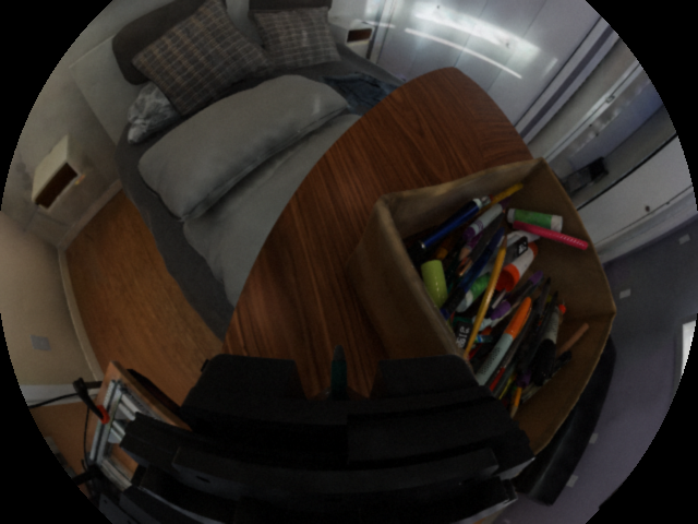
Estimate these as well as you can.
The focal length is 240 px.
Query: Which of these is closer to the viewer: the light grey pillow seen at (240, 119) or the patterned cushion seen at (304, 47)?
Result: Should be the light grey pillow.
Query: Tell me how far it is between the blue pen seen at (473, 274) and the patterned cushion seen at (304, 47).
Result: Around 144.6 cm, point to point.
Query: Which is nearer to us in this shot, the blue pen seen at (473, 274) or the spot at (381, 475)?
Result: The spot at (381, 475) is closer to the camera.
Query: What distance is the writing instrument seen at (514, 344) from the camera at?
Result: Looks like 17.5 cm.
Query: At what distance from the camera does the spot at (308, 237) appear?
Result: 22.8 cm from the camera.
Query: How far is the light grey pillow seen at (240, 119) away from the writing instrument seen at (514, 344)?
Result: Roughly 73.1 cm in a straight line.
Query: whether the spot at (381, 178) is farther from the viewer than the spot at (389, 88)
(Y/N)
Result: N
